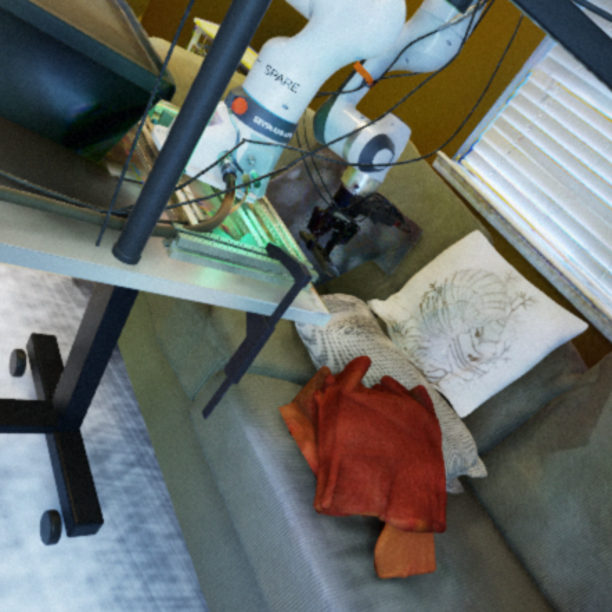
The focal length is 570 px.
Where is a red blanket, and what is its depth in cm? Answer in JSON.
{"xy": [388, 467], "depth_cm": 107.0}
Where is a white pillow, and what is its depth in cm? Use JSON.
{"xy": [492, 308], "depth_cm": 142.0}
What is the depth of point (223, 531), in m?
1.274
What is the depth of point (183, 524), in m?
1.396
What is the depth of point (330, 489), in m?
1.046
